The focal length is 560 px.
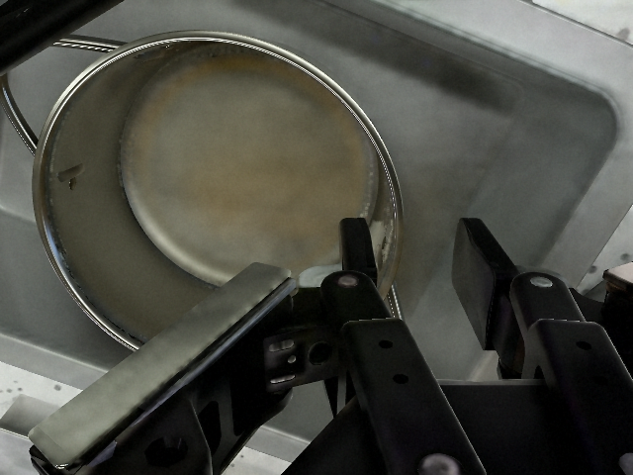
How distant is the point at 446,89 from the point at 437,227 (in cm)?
6.1

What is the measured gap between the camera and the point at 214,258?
0.881 feet

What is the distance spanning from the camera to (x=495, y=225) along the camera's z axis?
0.220 metres

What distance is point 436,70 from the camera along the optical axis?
0.227m

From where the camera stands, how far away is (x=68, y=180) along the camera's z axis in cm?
21.2

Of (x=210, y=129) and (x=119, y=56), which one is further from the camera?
(x=210, y=129)

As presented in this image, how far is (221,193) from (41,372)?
103 millimetres

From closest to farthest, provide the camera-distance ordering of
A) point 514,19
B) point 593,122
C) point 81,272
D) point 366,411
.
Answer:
point 366,411
point 514,19
point 593,122
point 81,272

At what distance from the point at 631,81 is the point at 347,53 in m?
0.107

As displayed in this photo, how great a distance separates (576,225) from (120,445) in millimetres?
150

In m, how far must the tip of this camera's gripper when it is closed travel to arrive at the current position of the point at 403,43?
0.097

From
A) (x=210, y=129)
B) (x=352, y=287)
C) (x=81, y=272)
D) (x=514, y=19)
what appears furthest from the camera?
(x=210, y=129)

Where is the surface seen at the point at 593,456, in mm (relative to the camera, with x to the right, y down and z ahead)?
(36, 29, 74)

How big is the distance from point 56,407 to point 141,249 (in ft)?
0.242

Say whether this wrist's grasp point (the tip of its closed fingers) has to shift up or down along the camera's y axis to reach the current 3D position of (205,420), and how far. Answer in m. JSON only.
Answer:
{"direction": "down", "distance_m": 0.030}

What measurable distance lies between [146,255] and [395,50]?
0.460 feet

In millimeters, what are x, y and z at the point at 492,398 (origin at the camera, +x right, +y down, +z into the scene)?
(29, 26, 93)

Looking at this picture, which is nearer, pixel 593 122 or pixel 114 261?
pixel 593 122

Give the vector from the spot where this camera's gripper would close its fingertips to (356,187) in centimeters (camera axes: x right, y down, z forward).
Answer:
(-1.0, -2.4, 7.8)

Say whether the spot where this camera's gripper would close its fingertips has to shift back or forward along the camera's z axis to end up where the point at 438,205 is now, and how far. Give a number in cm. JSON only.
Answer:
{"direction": "forward", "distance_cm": 8.1}

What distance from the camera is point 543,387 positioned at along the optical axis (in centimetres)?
9.5

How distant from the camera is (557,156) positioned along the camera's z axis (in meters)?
0.193

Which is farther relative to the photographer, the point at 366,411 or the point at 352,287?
the point at 352,287

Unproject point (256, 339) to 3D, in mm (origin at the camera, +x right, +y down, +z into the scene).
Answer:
(-12, 20, 110)

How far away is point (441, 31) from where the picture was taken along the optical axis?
15.9cm

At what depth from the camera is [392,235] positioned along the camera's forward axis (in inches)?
7.75

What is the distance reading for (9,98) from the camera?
19.1 centimetres
